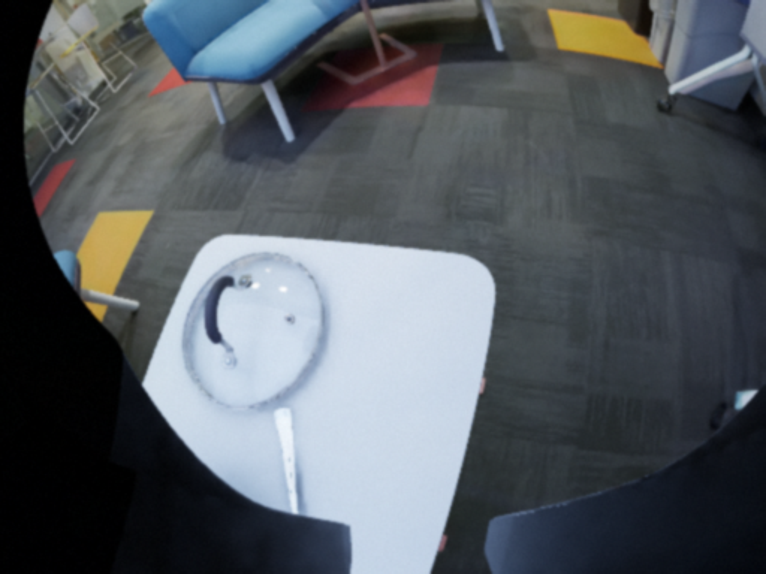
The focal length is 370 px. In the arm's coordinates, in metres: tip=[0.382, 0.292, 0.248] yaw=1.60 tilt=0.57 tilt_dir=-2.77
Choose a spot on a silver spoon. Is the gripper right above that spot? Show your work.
Silver spoon: pixel (282, 416)
Spot straight below the gripper: (448, 482)
Offset right in the picture ≈ -0.145 m
Offset up in the picture ≈ 0.055 m
Picture right, in the arm's axes = (cos(yaw), sin(yaw)) = (cos(1.60), sin(1.60)) = (-0.029, 1.000)
Picture up, in the arm's axes = (-sin(yaw), cos(yaw)) = (-1.000, -0.029)
Move = offset right · picture right + offset up · picture up = -0.145 · (-0.029, 1.000) + 0.055 · (-1.000, -0.029) = (-0.051, -0.147) m
Goal = tip + move = (0.382, 0.292) + (-0.051, -0.147) = (0.331, 0.145) m
Length of the move = √((-0.051)² + (-0.147)²) = 0.156 m
Lined up (within 0.02 m)? 0.156 ≥ 0.02, so no
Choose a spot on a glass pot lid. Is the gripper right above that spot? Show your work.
Glass pot lid: pixel (261, 299)
Spot straight below the gripper: (448, 482)
Offset right in the picture ≈ -0.167 m
Offset up in the picture ≈ 0.162 m
Picture right, in the arm's axes = (cos(yaw), sin(yaw)) = (cos(1.60), sin(1.60)) = (-0.029, 1.000)
Picture up, in the arm's axes = (-sin(yaw), cos(yaw)) = (-1.000, -0.029)
Move = offset right · picture right + offset up · picture up = -0.167 · (-0.029, 1.000) + 0.162 · (-1.000, -0.029) = (-0.157, -0.172) m
Goal = tip + move = (0.382, 0.292) + (-0.157, -0.172) = (0.225, 0.120) m
Length of the move = √((-0.157)² + (-0.172)²) = 0.233 m
Lined up (within 0.02 m)? 0.233 ≥ 0.02, so no
